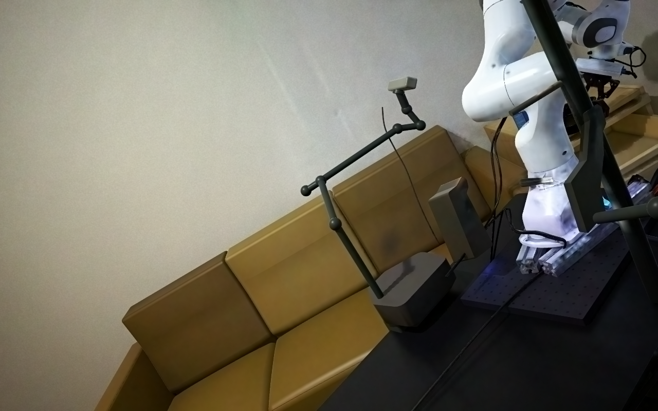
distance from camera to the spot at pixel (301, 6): 6.9 feet
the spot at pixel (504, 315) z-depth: 3.6 feet
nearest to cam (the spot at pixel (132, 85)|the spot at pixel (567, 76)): the spot at pixel (567, 76)
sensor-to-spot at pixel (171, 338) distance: 7.6 feet
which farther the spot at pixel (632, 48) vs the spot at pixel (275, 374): the spot at pixel (275, 374)
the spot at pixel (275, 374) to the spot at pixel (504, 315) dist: 3.8 feet
